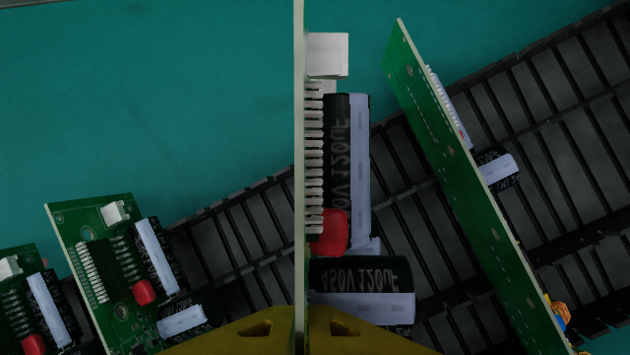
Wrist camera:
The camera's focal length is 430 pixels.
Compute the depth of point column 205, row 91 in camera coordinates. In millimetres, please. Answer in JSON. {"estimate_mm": 264}
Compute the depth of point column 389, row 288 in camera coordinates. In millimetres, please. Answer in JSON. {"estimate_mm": 107}
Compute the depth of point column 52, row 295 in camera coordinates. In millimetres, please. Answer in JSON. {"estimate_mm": 220}
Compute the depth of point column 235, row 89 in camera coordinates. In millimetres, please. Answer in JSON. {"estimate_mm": 262}
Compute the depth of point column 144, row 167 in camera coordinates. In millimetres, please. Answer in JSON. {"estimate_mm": 267}
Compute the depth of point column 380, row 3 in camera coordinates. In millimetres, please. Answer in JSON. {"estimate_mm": 255}
